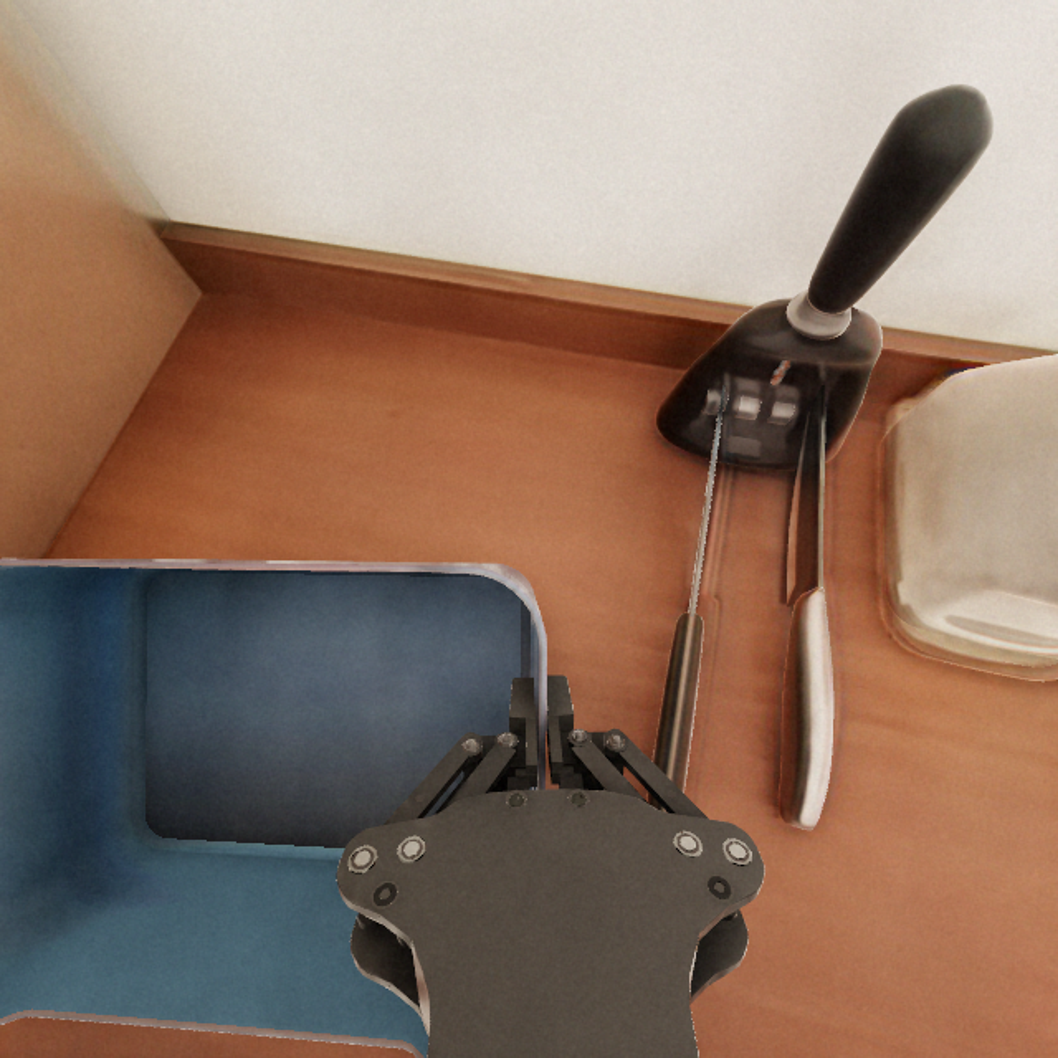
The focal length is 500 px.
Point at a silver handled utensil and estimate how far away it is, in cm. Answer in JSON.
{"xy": [814, 701], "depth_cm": 25.4}
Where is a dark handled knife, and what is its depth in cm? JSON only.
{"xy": [676, 766], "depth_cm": 24.7}
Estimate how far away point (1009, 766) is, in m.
0.278
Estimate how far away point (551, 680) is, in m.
0.169
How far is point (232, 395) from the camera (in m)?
0.384
